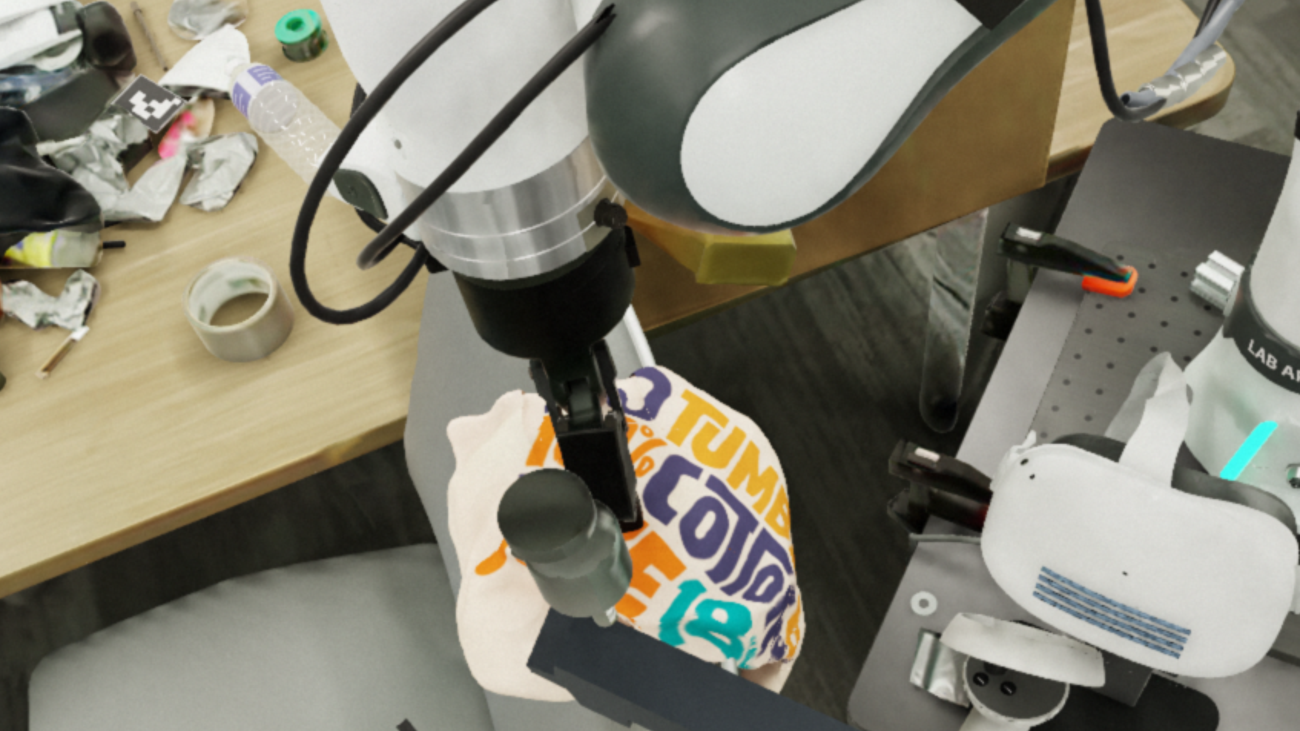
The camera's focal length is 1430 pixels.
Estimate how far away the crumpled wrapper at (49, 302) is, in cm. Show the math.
True size: about 9.3 cm
Edges: (3, 305), (99, 299)
Apparent size = sqrt((99 - 3)^2 + (305 - 299)^2) = 96 px
Depth = focal length * true size / apparent size = 1430 * 9.3 / 96 = 138.5 cm
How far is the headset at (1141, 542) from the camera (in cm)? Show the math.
True size: about 18.1 cm
Edges: (1058, 436), (1241, 671)
Apparent size = sqrt((1241 - 1058)^2 + (671 - 436)^2) = 298 px
Depth = focal length * true size / apparent size = 1430 * 18.1 / 298 = 86.9 cm
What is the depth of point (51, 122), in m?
1.429
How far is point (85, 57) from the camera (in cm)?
146.2
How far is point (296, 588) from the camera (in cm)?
134.4
